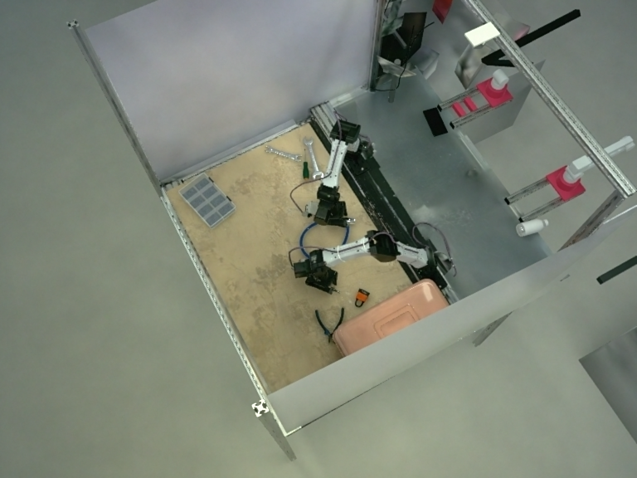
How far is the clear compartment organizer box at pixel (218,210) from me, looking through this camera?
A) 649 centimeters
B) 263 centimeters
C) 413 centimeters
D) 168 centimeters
B) 263 centimeters
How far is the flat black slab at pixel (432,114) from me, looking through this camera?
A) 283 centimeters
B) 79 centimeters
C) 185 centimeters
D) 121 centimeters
A) 283 centimeters
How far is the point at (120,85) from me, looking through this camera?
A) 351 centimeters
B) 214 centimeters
B) 214 centimeters
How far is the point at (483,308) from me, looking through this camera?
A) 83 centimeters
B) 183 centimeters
B) 183 centimeters
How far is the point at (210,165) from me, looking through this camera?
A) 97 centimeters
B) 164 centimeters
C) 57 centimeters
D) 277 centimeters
D) 277 centimeters
